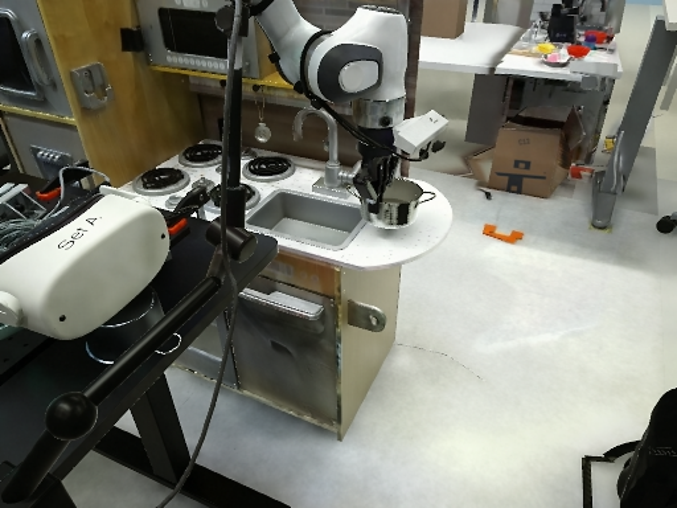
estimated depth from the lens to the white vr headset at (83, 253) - 0.48 m
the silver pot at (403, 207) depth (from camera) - 0.96 m
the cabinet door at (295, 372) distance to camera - 1.23 m
